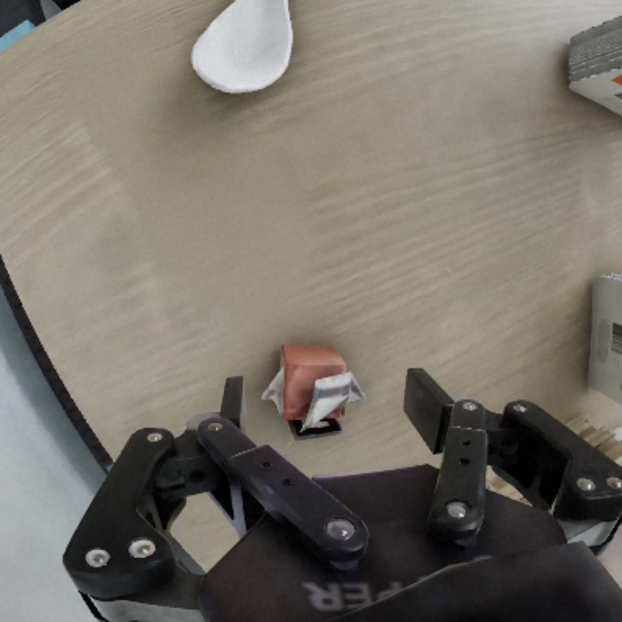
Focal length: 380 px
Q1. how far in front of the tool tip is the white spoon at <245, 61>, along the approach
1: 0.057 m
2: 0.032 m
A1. 2: 0.032 m

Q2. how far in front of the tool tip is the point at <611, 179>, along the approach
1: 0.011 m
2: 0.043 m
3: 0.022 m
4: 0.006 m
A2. 2: 0.043 m

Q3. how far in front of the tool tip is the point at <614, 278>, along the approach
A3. 0.022 m

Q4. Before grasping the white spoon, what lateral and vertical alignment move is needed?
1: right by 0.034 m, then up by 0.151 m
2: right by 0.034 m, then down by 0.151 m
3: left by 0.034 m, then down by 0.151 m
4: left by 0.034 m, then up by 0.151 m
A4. 4: left by 0.034 m, then up by 0.151 m

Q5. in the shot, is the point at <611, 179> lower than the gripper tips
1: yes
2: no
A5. 2: no

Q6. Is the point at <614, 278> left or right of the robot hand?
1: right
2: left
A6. 1: right

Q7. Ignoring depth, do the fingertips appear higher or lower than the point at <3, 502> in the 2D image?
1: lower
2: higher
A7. 2: higher

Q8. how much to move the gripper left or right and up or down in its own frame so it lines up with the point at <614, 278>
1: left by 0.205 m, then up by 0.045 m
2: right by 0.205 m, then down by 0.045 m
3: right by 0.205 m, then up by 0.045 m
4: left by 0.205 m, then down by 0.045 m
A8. 3: right by 0.205 m, then up by 0.045 m

